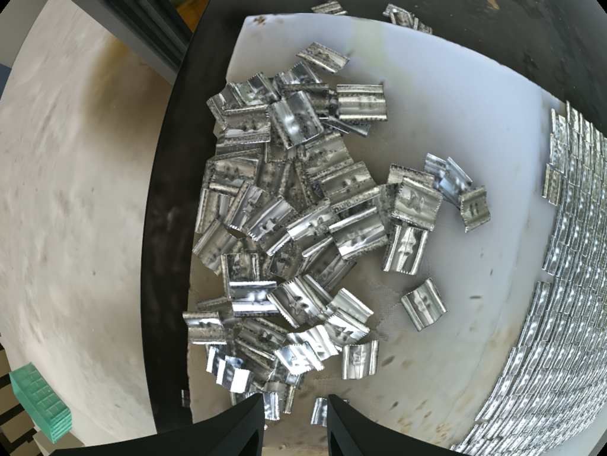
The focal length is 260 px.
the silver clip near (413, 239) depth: 0.086 meters
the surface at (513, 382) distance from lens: 0.089 meters
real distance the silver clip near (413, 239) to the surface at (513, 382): 0.112 meters
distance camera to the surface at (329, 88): 0.089 meters
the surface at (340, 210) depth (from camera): 0.084 meters
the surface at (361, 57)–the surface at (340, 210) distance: 0.068 meters
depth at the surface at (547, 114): 0.083 meters
